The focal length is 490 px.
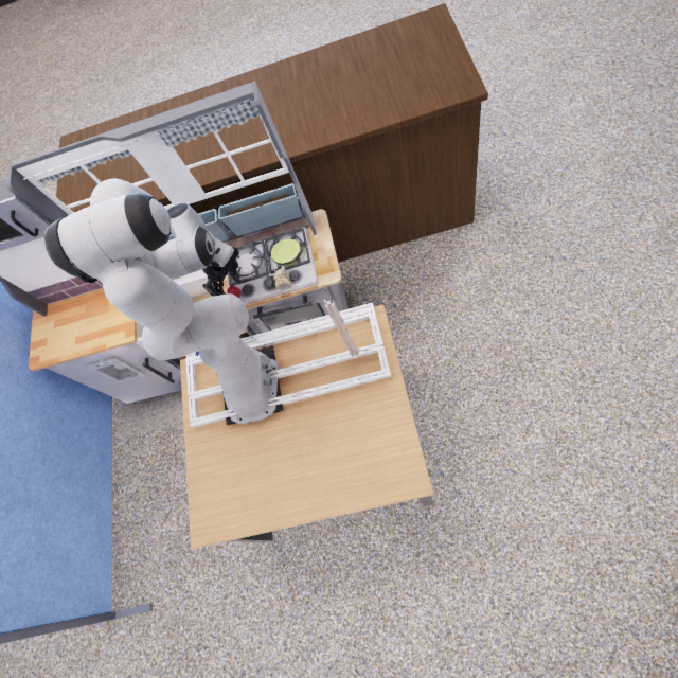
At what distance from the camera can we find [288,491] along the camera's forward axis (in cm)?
130.6

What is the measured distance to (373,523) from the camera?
1.729 metres

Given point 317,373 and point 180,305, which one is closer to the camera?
point 180,305

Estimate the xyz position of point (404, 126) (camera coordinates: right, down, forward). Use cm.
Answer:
(20.8, -67.9, 156.1)

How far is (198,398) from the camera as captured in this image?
1.462 m

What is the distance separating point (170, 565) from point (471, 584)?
1090 millimetres

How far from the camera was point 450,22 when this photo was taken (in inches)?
64.67

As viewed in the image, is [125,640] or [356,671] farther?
[125,640]

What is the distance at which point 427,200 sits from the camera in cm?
191.4

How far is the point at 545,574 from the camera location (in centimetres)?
156.1

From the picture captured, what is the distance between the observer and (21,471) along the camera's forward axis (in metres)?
1.547

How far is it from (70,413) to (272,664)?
1.145 m

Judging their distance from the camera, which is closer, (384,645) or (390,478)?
(390,478)

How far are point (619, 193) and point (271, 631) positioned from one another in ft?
7.039

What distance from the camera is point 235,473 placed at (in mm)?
1356

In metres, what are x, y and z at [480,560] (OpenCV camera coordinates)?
(0.467, 0.733, 1.614)

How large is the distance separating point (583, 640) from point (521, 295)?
3.868ft

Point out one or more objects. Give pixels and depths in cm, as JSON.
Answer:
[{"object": "light green plate", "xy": [281, 251], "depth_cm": 156.4}]
